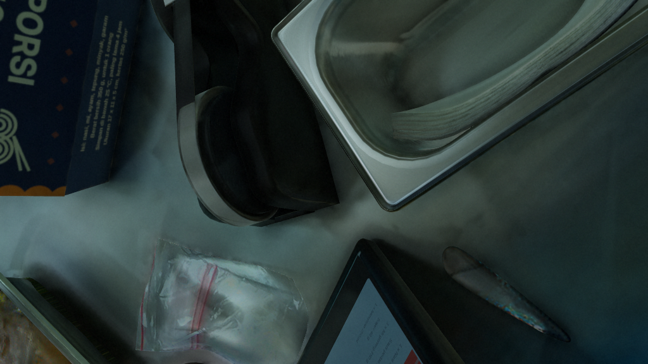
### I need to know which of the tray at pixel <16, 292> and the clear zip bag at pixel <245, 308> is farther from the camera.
The tray, it's more distant.

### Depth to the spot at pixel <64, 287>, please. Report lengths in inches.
The camera is 17.4 inches from the spot at pixel <64, 287>.

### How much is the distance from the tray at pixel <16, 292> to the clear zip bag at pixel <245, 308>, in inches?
Estimated: 8.2 inches.

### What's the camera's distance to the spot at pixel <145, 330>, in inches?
15.8 inches from the camera.

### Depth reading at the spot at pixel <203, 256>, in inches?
Somewhere near 14.7 inches.

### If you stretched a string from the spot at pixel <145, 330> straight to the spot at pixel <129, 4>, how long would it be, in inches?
10.2 inches

